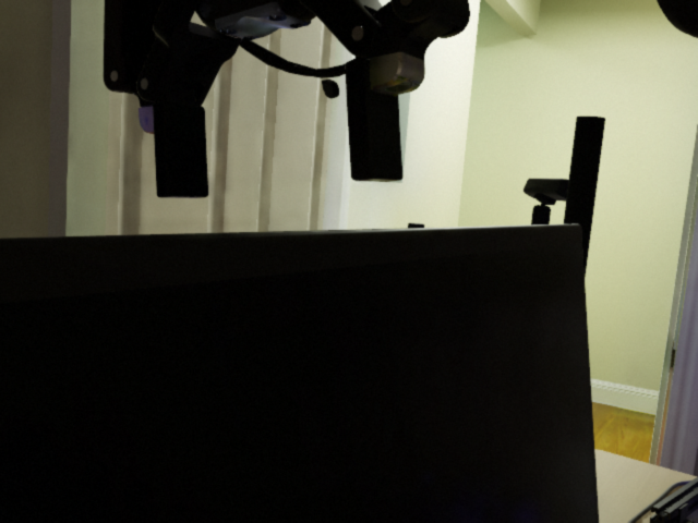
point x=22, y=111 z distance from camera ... 987 millimetres
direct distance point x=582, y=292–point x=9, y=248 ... 270 millimetres
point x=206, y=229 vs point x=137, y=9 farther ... point x=206, y=229
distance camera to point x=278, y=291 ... 139 millimetres
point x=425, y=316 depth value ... 189 millimetres
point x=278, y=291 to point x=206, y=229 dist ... 1083 millimetres
